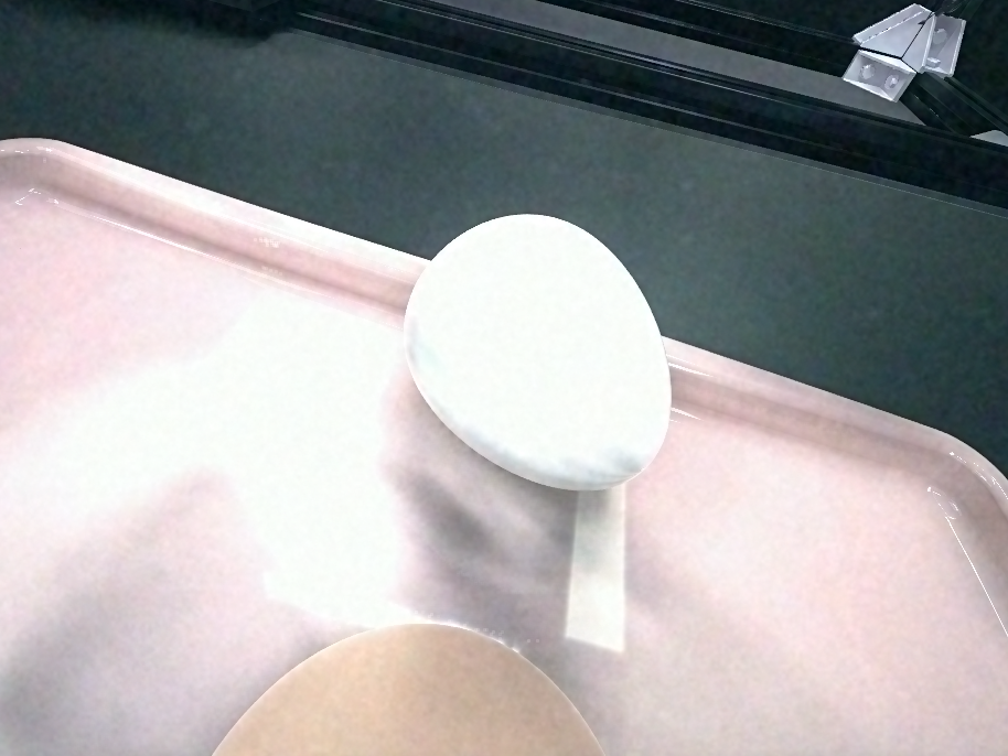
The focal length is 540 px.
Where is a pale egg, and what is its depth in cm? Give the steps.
Pixel: (501, 331)
Opposite edges: (441, 251), (651, 461)
Size in the image = √((651 - 441)² + (461 - 251)²) = 297 px
Actual size ≈ 4.1 cm
Depth = focal length · actual size / size in the image = 540 · 4.1 / 297 = 7.5 cm
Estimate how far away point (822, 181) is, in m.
0.218
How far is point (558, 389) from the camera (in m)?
0.068
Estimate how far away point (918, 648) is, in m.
0.083
